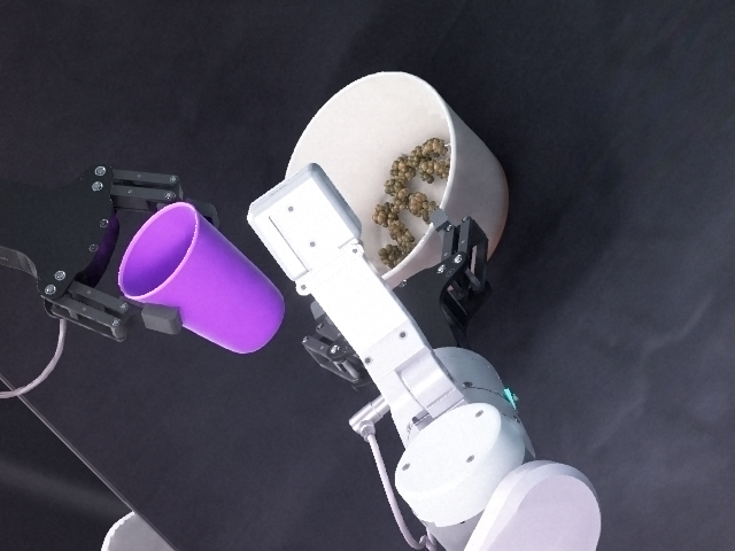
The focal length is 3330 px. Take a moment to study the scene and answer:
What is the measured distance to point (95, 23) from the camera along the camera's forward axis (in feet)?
7.274

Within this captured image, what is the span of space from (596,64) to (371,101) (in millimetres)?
134

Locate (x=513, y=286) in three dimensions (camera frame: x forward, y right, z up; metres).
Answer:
(1.896, 0.083, -0.006)

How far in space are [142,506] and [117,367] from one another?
0.101 metres

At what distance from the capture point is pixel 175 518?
202.8cm

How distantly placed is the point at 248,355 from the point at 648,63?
322 mm

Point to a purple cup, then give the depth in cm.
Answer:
(164, 264), 190.9 cm

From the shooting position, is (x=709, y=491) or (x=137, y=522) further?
(x=137, y=522)

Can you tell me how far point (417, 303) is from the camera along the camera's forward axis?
171.6 centimetres

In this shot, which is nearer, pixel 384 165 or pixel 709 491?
pixel 709 491

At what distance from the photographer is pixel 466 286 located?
1.739m

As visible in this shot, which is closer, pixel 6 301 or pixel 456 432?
pixel 456 432

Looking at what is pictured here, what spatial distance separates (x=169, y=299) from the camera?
1859 mm

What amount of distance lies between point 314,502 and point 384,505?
0.056m

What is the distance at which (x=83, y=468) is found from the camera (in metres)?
3.052

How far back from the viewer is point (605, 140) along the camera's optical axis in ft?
6.172

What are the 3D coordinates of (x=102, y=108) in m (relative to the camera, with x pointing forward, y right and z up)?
(2.187, -0.174, 0.110)

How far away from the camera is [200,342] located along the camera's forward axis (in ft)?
6.753
